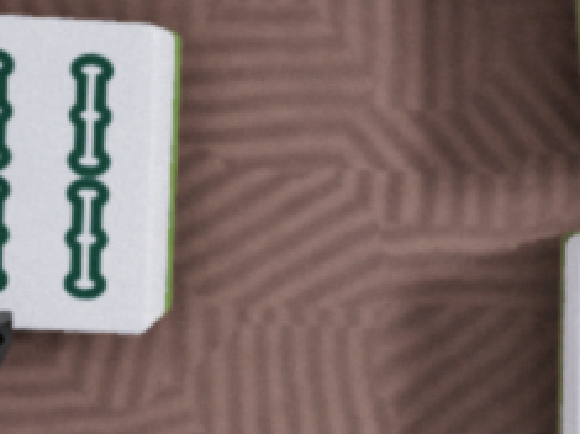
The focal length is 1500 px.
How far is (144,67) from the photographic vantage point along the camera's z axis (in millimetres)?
241

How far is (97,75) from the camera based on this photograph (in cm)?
24.2

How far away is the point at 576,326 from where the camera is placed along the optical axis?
0.240m

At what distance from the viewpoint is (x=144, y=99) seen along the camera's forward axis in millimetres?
241

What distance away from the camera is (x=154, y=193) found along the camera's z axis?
0.799 feet

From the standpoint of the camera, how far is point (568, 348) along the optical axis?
9.78 inches

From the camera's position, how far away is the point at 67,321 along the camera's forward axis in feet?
0.804
